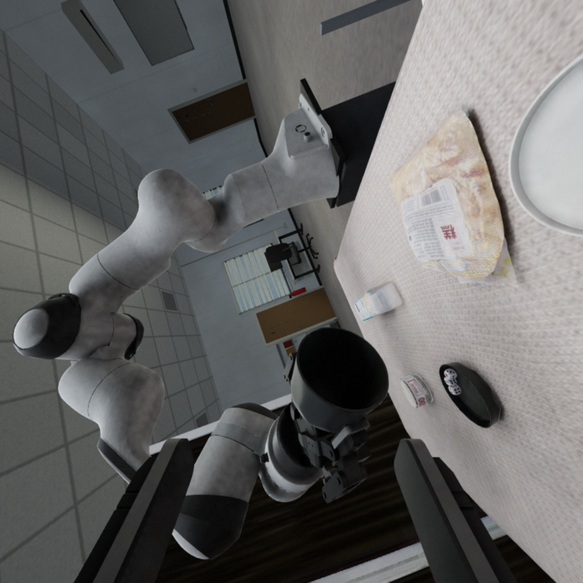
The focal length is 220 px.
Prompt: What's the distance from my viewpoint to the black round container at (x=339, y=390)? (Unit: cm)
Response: Estimated at 22.8 centimeters.

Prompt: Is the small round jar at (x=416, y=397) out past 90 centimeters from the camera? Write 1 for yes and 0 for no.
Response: 0

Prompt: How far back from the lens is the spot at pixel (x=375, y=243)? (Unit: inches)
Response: Its depth is about 16.7 inches.

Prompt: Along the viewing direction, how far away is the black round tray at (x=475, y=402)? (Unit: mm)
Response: Its depth is about 295 millimeters.

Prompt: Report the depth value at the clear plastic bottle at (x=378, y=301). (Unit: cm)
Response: Its depth is about 40.2 centimeters.

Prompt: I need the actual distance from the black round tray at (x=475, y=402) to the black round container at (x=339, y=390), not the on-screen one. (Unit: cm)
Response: Estimated: 21.3 centimeters.

